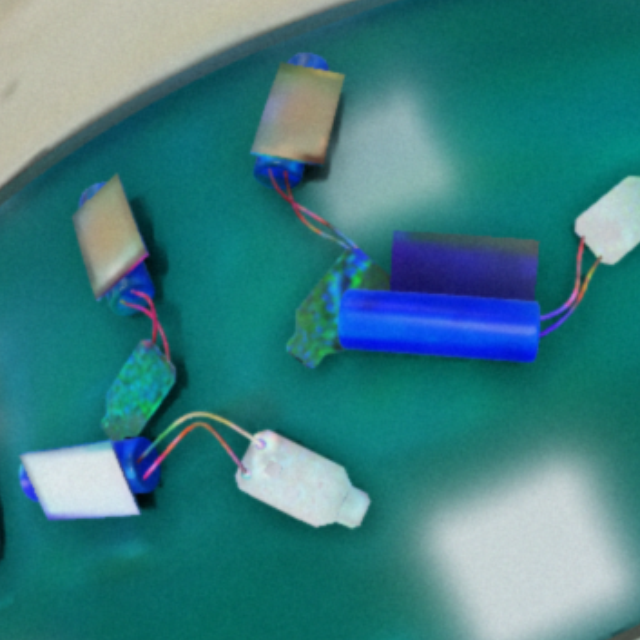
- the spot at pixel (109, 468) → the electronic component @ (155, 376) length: 3.5 centimetres
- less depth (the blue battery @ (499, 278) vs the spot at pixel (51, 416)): the blue battery @ (499, 278)
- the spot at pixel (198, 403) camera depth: 17.7 centimetres
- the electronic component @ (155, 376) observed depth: 17.1 centimetres
